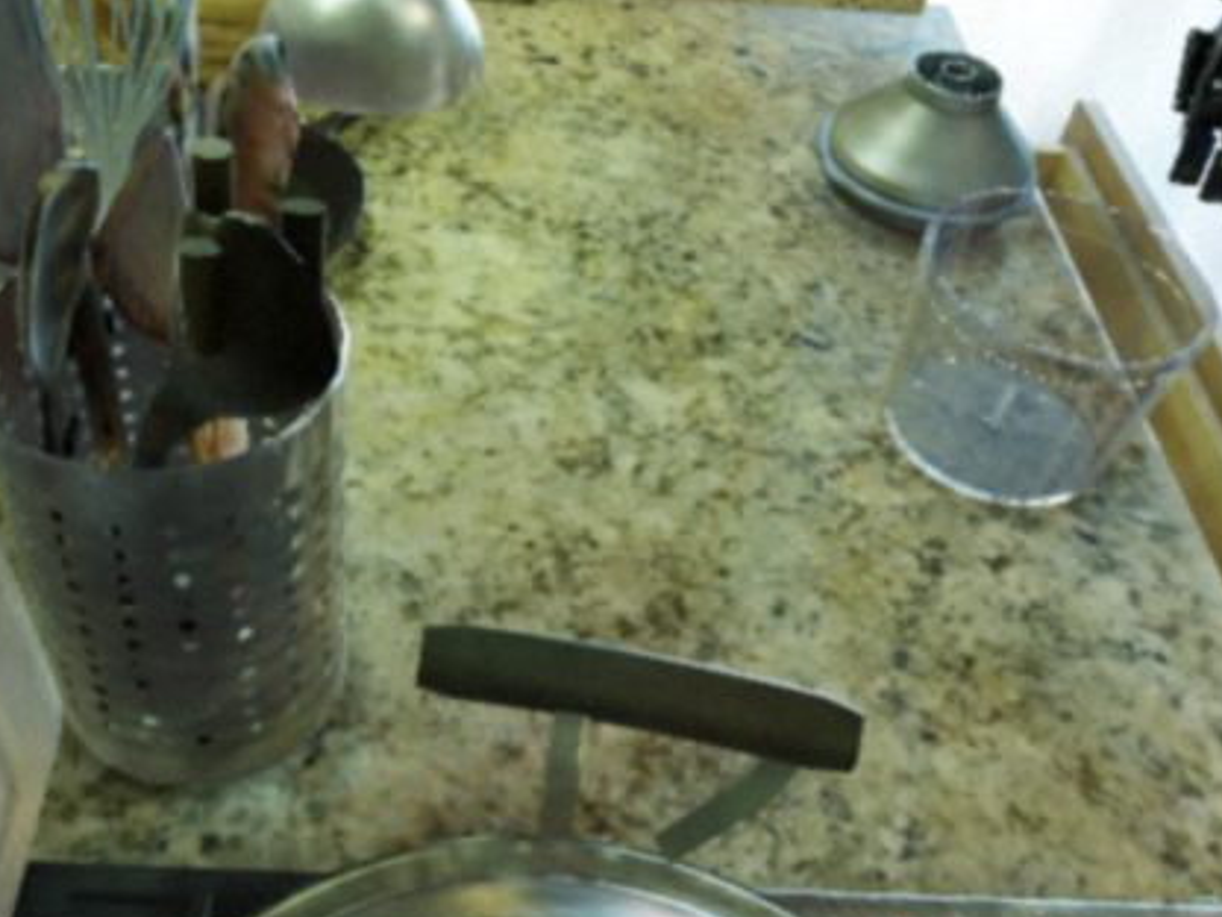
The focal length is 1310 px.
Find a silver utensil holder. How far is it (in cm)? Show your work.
Pixel: (301, 636)
Edges: (12, 529), (346, 532)
Span in the image = sqrt((346 - 12)^2 + (532 - 529)^2) = 334 px
Real span: about 11.3 cm
Distance from the camera = focal length * real span / span in the image = 1310 * 11.3 / 334 = 44.3 cm
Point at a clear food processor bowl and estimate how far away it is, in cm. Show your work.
Pixel: (1058, 280)
Edges: (996, 502), (1096, 203)
Span in the image = sqrt((1096 - 996)^2 + (502 - 203)^2) = 315 px
Real span: about 16.1 cm
Distance from the camera = focal length * real span / span in the image = 1310 * 16.1 / 315 = 67.0 cm
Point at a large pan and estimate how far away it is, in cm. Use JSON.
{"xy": [486, 677], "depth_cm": 40.4}
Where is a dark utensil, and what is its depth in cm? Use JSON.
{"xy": [242, 313], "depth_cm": 28.8}
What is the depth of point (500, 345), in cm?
71.6
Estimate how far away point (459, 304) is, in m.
0.737
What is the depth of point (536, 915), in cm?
37.1
